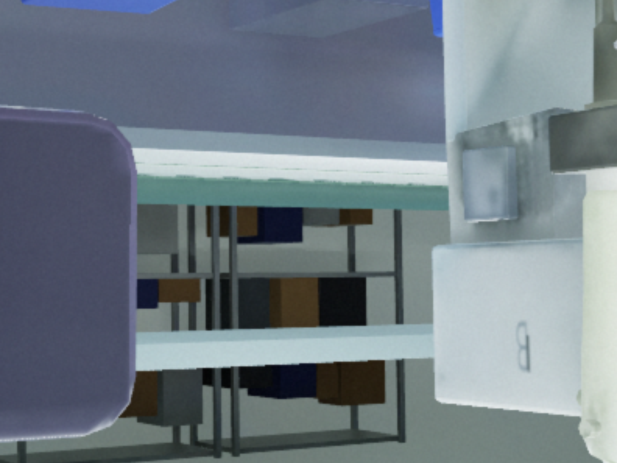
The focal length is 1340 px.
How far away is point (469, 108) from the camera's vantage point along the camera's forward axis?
3.026 feet

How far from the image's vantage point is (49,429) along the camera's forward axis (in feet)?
0.699

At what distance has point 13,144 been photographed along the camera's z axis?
0.688 ft

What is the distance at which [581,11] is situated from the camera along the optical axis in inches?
38.65

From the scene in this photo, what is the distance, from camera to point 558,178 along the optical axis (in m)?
0.851

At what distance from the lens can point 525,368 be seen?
0.850 metres

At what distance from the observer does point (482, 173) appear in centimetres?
89.4

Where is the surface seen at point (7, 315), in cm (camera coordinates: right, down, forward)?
(-4.8, 1.3, 20.9)

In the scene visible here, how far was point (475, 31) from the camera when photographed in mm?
928

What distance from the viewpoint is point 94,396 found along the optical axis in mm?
218

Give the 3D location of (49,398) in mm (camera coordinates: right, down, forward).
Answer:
(-42, 27, 213)

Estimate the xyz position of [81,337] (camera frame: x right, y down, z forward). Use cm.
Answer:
(-3.7, 1.7, 21.7)
